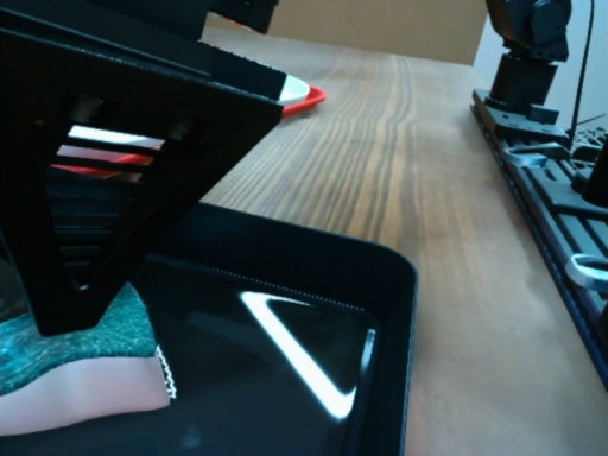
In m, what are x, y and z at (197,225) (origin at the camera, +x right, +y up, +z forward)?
(-0.055, 0.002, 0.243)

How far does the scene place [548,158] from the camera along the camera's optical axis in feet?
1.51

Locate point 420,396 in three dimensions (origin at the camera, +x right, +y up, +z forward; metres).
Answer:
(0.051, -0.073, 0.203)

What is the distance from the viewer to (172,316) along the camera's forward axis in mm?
215

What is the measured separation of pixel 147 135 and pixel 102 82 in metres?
0.01

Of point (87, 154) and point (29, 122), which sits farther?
point (87, 154)

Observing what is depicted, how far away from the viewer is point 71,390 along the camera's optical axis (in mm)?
157

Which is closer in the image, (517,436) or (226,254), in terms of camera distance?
(517,436)

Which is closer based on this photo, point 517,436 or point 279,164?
point 517,436

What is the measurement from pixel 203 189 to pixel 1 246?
0.158 feet

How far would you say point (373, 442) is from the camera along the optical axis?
0.15m

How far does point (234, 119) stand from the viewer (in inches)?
4.21

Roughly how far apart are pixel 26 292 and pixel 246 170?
29.3 cm

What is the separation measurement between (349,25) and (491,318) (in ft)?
3.31

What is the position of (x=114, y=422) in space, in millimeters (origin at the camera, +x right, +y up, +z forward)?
(-66, -67, 163)

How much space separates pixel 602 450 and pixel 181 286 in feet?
0.65

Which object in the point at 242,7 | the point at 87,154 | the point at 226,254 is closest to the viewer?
the point at 242,7

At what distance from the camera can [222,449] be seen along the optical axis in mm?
160

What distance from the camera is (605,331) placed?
0.23 meters

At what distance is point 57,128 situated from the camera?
17.6 cm

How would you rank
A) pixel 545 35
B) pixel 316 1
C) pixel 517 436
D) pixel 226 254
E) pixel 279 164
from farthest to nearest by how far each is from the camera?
pixel 316 1
pixel 545 35
pixel 279 164
pixel 226 254
pixel 517 436

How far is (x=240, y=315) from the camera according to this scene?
0.726 ft

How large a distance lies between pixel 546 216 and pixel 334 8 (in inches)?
36.38
